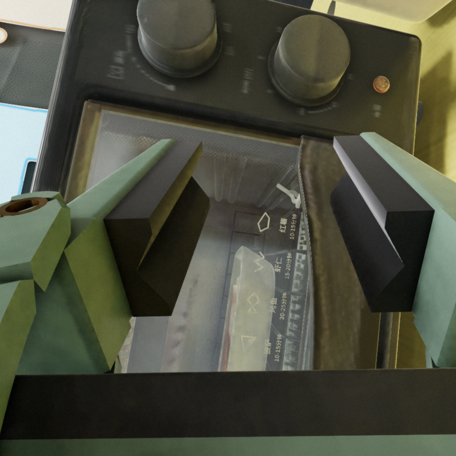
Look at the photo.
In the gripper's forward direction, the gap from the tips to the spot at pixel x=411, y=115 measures 8.4 centimeters.
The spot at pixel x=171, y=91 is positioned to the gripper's left.
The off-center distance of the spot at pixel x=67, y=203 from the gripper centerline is 8.7 centimeters left.
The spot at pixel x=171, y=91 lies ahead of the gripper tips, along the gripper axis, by 7.1 centimeters.
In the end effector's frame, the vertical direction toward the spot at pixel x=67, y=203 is down.
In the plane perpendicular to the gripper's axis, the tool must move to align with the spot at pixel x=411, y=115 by 7.4 centimeters right and 0.2 centimeters up.
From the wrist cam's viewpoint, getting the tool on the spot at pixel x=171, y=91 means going up.
